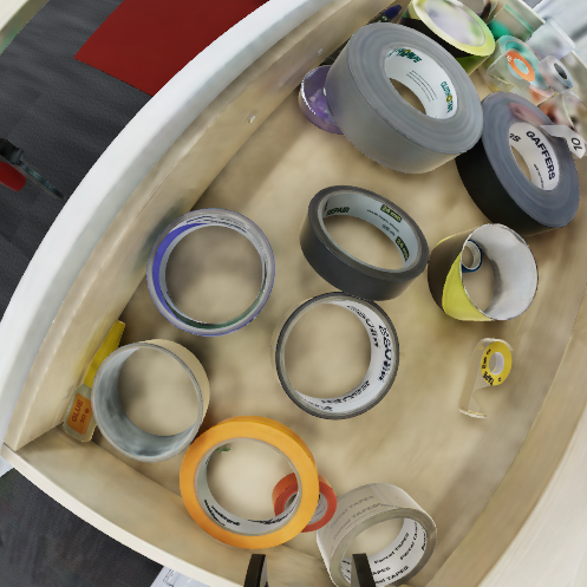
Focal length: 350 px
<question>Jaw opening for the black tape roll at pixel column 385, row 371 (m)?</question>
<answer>approximately 0.088 metres</answer>
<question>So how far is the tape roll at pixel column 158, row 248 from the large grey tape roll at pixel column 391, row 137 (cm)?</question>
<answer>approximately 18.5 centimetres</answer>
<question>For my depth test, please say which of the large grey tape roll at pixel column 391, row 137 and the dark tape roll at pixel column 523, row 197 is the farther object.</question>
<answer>the dark tape roll</answer>
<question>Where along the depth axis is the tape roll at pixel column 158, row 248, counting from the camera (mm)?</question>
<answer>approximately 208 millimetres</answer>
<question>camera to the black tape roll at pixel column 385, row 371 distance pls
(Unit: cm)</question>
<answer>approximately 24.3 centimetres</answer>
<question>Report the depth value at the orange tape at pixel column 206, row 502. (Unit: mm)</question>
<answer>approximately 236 millimetres</answer>
